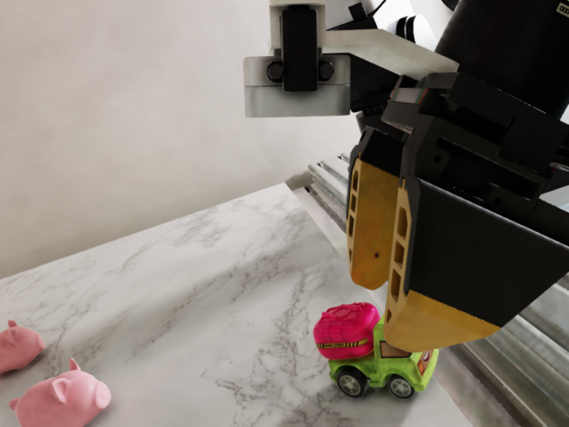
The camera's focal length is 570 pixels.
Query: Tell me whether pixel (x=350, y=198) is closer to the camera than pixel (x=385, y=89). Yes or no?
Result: yes
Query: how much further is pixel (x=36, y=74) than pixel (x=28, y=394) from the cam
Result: 428mm
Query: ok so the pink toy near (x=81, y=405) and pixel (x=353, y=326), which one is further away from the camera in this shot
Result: the pink toy near (x=81, y=405)
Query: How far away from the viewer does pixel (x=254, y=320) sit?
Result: 360mm
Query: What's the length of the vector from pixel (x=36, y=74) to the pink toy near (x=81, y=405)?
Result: 556mm
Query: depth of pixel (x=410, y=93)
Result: 218mm
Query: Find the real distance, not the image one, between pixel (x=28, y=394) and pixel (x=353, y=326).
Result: 180mm
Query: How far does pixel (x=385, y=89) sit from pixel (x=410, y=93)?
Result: 219mm
